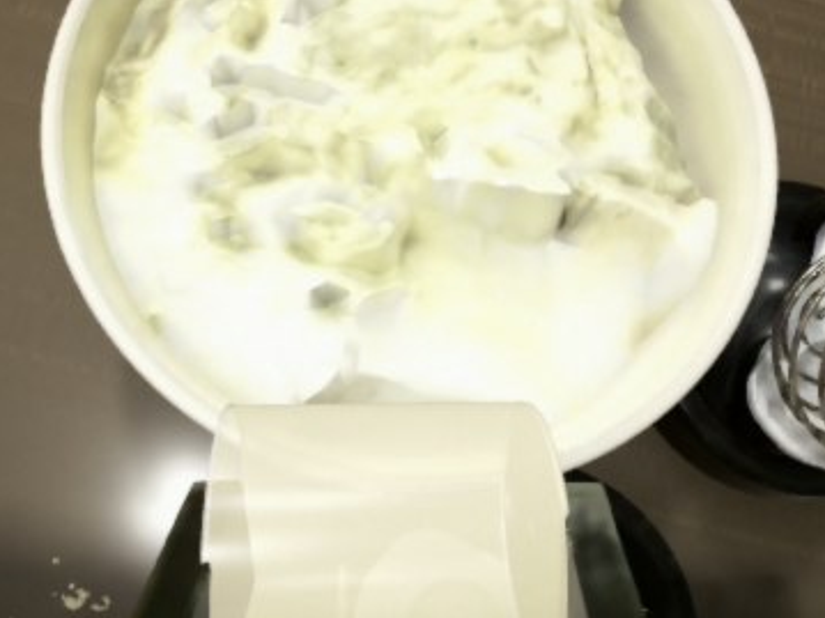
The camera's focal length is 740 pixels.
[INFO] forward gap from the fingertips along the approach axis to the silver wire ball @ (796, 288) (millimetres): 61
[INFO] range to the white bowl @ (725, 122) from gripper tips (millimetres): 128
[INFO] gripper line to the silver wire ball @ (796, 288), vertical (wrist cam) (millimetres): up 14
[INFO] the silver wire ball @ (796, 288) left-right offset from the gripper axis (millimetres): right 89
